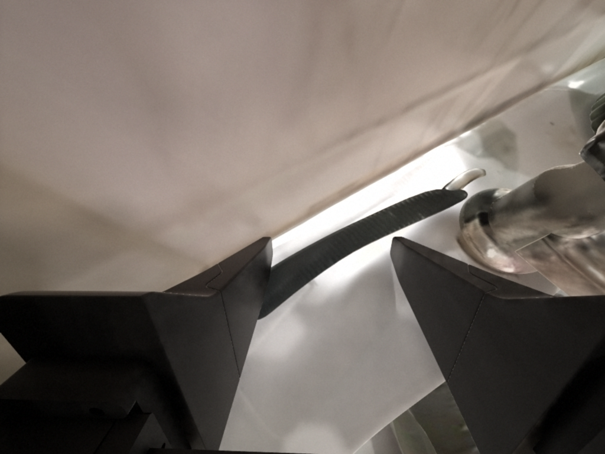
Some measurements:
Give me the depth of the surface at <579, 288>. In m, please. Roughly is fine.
0.08
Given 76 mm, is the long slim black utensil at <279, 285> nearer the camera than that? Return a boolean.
False
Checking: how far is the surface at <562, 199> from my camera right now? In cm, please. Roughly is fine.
8
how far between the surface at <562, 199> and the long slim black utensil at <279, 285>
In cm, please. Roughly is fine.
11
